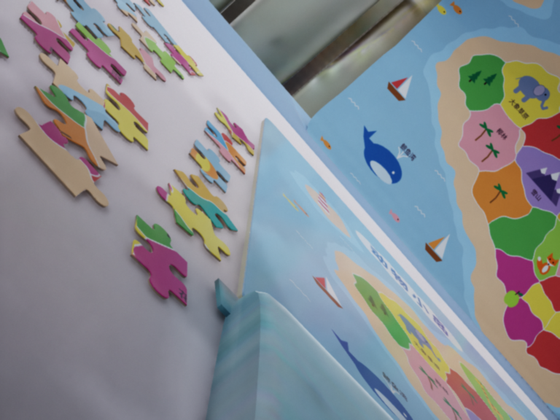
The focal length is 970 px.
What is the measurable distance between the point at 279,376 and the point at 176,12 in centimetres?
41.7

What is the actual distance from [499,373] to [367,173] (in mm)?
184

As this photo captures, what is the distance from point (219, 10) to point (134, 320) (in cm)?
60.2

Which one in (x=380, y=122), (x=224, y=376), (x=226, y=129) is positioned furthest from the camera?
(x=380, y=122)

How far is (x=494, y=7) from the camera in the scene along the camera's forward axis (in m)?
0.77

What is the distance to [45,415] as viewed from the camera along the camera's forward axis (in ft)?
0.58

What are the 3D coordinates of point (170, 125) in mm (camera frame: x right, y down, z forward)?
(-45, -35, 400)

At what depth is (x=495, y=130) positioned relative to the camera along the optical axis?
31.10 inches

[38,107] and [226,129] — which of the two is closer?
[38,107]

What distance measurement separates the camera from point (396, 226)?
0.75 meters

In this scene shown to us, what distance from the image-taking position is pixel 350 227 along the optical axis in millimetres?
562

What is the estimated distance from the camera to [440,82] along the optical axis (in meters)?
0.78

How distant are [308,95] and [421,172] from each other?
0.397 ft

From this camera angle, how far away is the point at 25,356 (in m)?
0.19

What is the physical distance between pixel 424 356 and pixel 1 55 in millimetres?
272

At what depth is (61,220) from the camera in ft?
0.80

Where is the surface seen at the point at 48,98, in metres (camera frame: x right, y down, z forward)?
(-0.070, -0.034, 0.294)

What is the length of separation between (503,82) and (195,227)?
517mm

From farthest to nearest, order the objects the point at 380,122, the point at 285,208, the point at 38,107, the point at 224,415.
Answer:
the point at 380,122 → the point at 285,208 → the point at 38,107 → the point at 224,415

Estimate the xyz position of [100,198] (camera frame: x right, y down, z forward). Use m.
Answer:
(-0.050, -0.003, 0.271)

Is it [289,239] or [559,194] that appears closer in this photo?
[289,239]

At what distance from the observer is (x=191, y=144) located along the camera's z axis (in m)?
0.41

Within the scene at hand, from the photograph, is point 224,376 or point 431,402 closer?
point 224,376
